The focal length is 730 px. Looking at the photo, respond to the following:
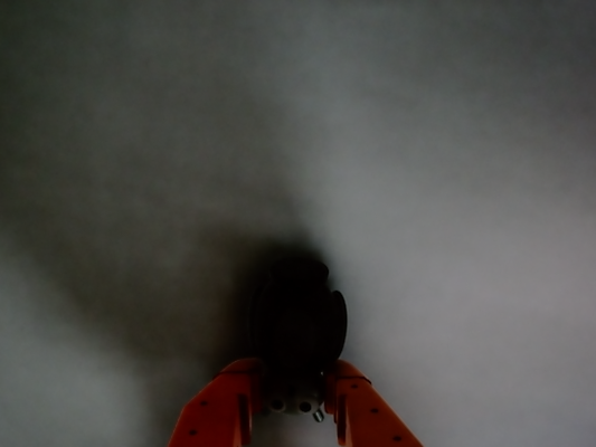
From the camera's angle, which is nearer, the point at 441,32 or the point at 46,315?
the point at 441,32

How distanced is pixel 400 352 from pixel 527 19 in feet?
0.274

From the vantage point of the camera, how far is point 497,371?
0.187 meters

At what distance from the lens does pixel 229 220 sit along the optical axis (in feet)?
0.547

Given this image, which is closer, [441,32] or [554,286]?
[441,32]

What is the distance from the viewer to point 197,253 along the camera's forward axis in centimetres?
17.0

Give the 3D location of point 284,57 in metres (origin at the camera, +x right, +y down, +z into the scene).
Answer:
(-0.003, -0.034, 0.152)

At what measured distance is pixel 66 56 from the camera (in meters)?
0.150

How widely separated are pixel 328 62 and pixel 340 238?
41mm

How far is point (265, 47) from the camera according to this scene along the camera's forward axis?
0.494 ft

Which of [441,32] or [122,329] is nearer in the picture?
[441,32]

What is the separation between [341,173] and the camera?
163 millimetres

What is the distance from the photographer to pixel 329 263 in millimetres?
172

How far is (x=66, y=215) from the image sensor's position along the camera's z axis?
0.165m

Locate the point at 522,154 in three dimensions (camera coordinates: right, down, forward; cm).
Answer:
(4.9, -1.5, 16.2)

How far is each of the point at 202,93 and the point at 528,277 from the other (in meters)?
0.088

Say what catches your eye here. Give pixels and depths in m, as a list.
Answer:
- grey figurine (305,319): 0.161 m
